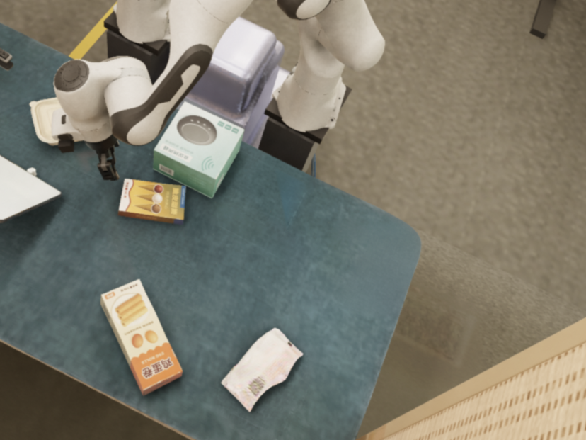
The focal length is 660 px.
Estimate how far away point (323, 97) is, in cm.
163.8
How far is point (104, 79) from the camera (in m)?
1.242
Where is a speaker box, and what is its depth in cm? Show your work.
Position in the image: (190, 153)
Opposite edges: (180, 182), (213, 115)
Apparent size = √((213 − 180)² + (182 − 115)²) = 75 px
Real size ≈ 18.2 cm
Depth = focal length × real size ÷ apparent size = 660 × 18.2 ÷ 75 = 160.2 cm
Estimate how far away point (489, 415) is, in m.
0.901
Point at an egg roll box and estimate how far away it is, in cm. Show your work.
Position in the image: (130, 306)
Opposite edges: (118, 287), (163, 385)
Apparent size = √((163 − 118)² + (385 − 287)²) = 108 px
Real size ≈ 22.5 cm
Depth = focal length × real size ÷ apparent size = 660 × 22.5 ÷ 108 = 137.5 cm
